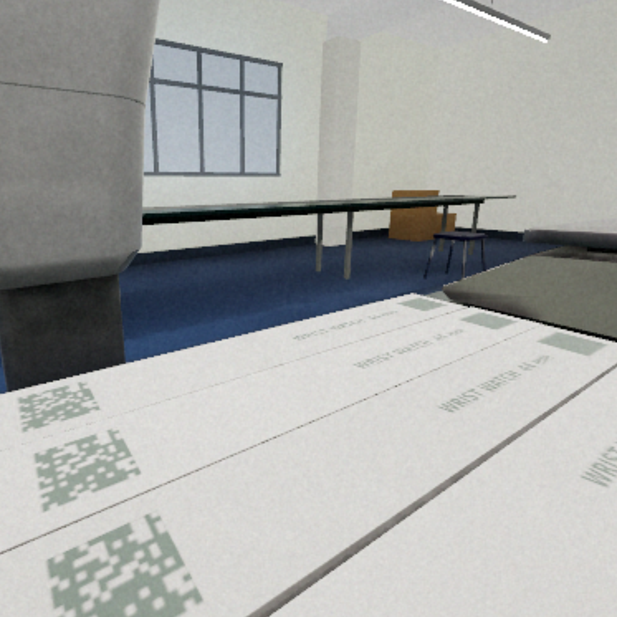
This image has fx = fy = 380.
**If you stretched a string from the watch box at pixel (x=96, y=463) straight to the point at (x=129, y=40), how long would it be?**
30.5 cm

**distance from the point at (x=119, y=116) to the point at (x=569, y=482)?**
31.1 cm

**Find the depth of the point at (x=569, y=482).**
7.5 cm

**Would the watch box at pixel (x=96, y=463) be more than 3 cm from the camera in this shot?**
yep

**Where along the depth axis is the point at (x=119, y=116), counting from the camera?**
25.3 cm

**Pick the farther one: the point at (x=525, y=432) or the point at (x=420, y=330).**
the point at (x=420, y=330)

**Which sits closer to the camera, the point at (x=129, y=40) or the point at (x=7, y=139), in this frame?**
the point at (x=7, y=139)

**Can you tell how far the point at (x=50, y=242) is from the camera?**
24.4 cm

